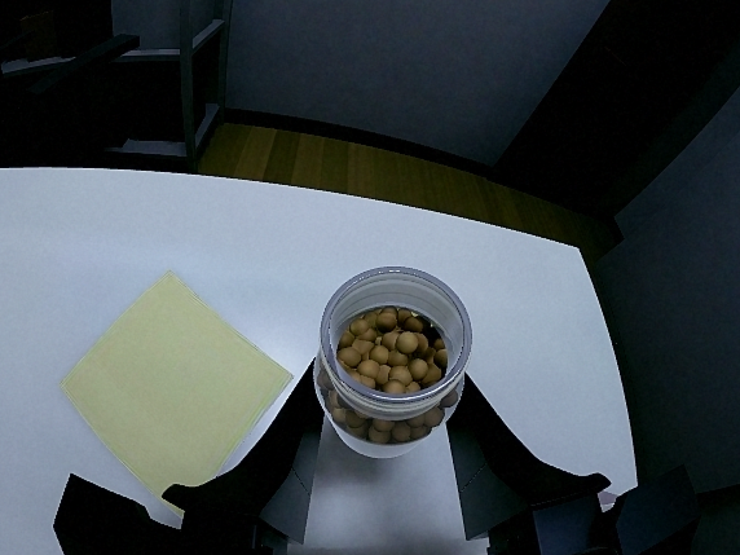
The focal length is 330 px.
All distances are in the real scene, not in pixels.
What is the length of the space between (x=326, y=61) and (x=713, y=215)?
188.3cm

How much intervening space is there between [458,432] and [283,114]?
5.134 ft

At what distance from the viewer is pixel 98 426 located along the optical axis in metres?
0.14

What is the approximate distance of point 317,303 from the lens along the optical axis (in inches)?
9.12

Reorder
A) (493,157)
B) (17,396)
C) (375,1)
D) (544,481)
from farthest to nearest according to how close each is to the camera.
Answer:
(493,157)
(375,1)
(17,396)
(544,481)

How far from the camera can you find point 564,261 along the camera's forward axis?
1.165ft

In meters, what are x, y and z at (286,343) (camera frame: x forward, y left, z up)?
(0.210, 0.055, -0.044)

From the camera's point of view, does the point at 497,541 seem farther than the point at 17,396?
No

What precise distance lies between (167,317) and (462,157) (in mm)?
1701

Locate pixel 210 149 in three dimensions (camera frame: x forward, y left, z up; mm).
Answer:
(1237, 697, 559)

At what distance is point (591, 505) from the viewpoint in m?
0.06

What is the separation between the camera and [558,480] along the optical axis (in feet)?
0.21

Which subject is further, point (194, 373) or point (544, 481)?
point (194, 373)

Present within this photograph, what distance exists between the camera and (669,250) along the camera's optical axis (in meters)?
1.14

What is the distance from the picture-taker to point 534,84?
1210mm

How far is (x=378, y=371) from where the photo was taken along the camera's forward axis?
89 millimetres

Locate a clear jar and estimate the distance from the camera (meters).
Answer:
[371, 419], 0.080 meters

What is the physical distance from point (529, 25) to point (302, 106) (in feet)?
3.54

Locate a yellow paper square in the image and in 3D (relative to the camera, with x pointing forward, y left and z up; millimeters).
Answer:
(199, 405), at (170, 103, -78)
